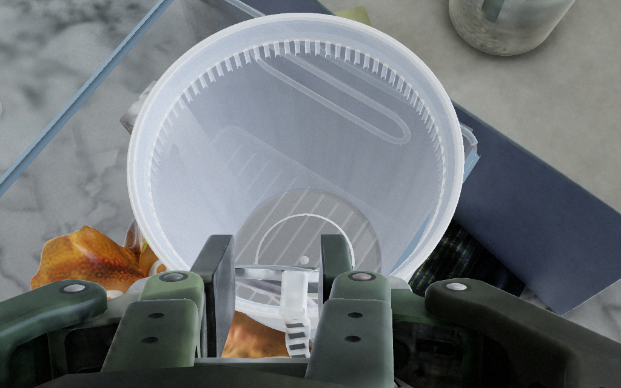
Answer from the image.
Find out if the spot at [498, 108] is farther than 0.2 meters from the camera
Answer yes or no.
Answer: Yes.
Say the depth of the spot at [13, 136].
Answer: 40.4 centimeters.
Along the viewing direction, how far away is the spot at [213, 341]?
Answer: 14.7 centimeters.
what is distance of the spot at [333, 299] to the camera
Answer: 11.3 centimeters.
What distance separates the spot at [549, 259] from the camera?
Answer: 31.7 centimeters.
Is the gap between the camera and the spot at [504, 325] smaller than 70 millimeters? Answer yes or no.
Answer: No.
